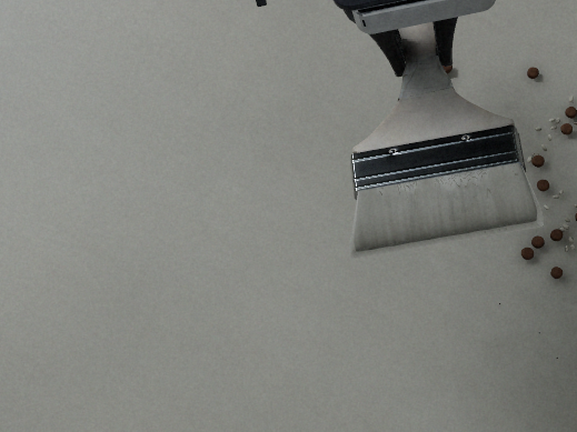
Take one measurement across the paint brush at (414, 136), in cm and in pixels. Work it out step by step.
Real size ≈ 8.9 cm
Edges: (353, 147), (513, 120)
Apparent size = sqrt((513 - 353)^2 + (147 - 120)^2) = 162 px
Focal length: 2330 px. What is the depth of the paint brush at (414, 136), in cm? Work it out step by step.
Distance from the camera = focal length * real size / apparent size = 2330 * 8.9 / 162 = 128.0 cm
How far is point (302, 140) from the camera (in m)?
1.436
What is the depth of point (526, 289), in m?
1.374
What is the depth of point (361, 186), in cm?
127.3
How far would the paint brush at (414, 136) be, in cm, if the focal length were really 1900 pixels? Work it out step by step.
Distance from the camera = focal length * real size / apparent size = 1900 * 8.9 / 162 = 104.4 cm
